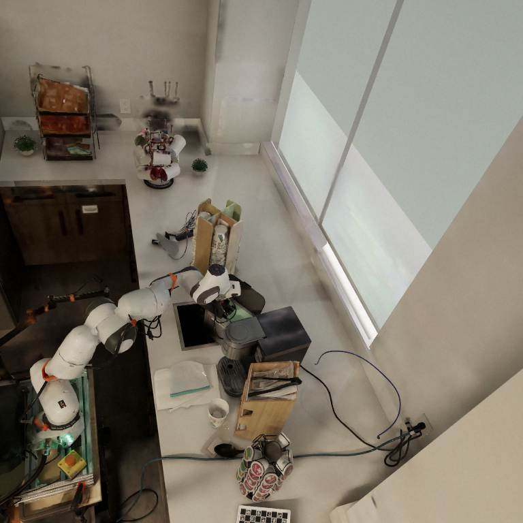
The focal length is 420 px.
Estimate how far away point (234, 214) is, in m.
2.146
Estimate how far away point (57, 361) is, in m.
1.408
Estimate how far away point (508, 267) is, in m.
1.288
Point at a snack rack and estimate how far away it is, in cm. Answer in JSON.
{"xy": [67, 122], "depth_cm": 276.4}
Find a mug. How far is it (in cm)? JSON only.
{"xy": [172, 168], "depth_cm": 272.6}
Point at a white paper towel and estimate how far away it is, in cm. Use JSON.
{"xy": [211, 395], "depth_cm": 187.5}
